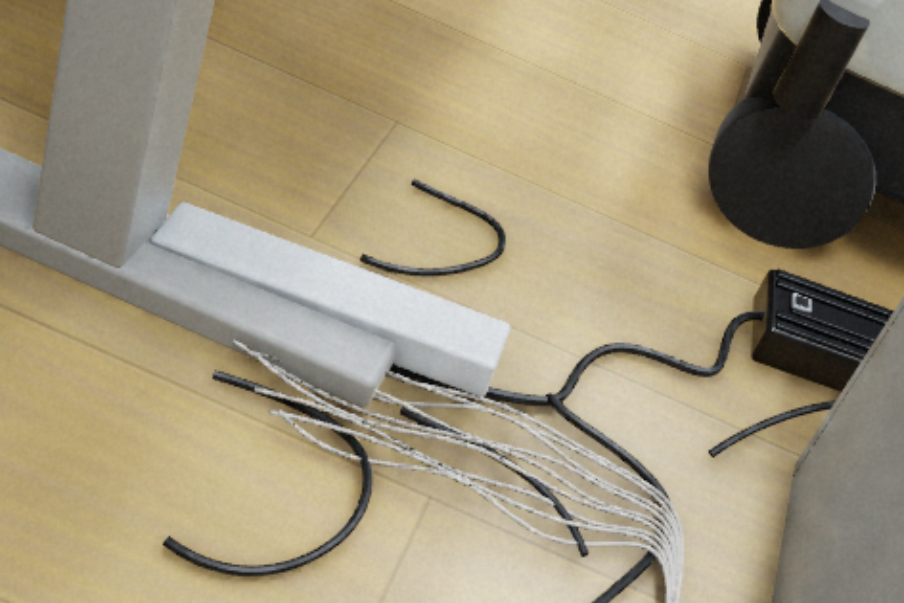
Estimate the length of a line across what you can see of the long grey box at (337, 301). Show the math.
True size ≈ 27.0 cm
Opposite edges: (155, 233), (497, 361)
Size in pixels = √((497 - 155)² + (361 - 233)²) = 365 px
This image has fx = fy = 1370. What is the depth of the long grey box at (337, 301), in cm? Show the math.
Distance from the camera = focal length × true size / size in pixels = 1370 × 27.0 / 365 = 101.3 cm
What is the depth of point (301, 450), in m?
0.95
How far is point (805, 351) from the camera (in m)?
1.19
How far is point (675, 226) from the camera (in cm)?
132.1
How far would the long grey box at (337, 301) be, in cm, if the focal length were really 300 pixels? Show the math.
Distance from the camera = focal length × true size / size in pixels = 300 × 27.0 / 365 = 22.2 cm
